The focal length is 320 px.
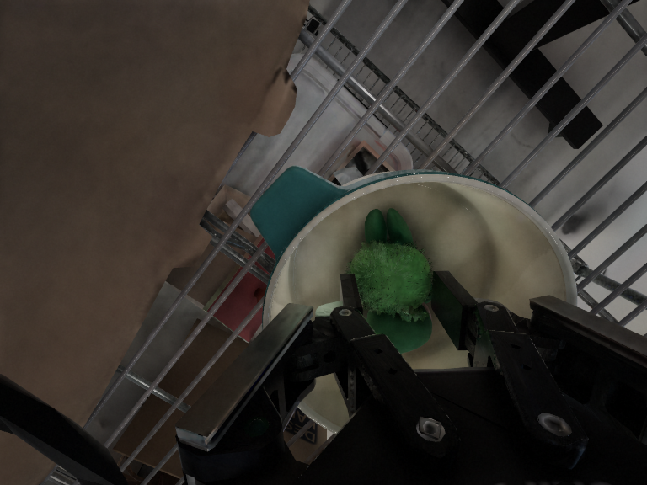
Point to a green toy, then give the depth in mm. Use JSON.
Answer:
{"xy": [390, 272], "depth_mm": 157}

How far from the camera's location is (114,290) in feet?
0.56

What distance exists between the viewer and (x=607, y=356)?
96 millimetres

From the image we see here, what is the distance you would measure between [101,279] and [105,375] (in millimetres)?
78

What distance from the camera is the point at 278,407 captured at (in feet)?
0.33

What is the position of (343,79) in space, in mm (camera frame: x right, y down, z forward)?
(10, -80, 158)

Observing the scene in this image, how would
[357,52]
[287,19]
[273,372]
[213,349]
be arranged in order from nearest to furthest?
[273,372] < [287,19] < [357,52] < [213,349]

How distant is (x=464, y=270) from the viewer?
0.604 ft

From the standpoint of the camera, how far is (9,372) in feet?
0.50

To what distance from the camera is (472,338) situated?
0.423 ft

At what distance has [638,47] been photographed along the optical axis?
6.06 inches

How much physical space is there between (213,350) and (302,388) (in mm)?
913

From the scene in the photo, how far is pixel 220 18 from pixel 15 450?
25.1cm

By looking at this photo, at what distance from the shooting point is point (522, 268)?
0.505ft

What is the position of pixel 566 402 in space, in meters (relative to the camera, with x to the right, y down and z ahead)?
(0.055, 0.036, 0.073)

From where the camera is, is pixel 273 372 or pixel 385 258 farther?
pixel 385 258

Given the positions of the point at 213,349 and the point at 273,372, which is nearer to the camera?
the point at 273,372

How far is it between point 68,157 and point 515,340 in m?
0.16
